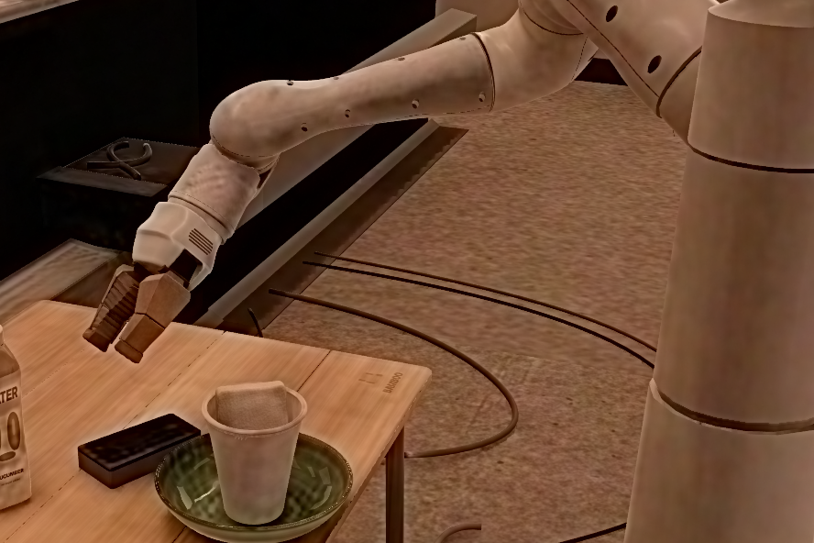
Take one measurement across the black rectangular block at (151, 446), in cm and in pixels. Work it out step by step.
Actual span ≈ 13.7 cm
Edges: (85, 471), (199, 429)
Span in pixels = √((199 − 85)² + (471 − 429)²) = 121 px
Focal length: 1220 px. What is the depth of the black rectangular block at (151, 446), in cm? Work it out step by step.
Depth = focal length × actual span / span in pixels = 1220 × 13.7 / 121 = 138.1 cm
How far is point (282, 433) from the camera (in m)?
1.199
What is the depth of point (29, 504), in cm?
129.9
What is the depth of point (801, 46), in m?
0.882
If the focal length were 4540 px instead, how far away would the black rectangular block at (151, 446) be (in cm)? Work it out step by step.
Depth = focal length × actual span / span in pixels = 4540 × 13.7 / 121 = 514.0 cm
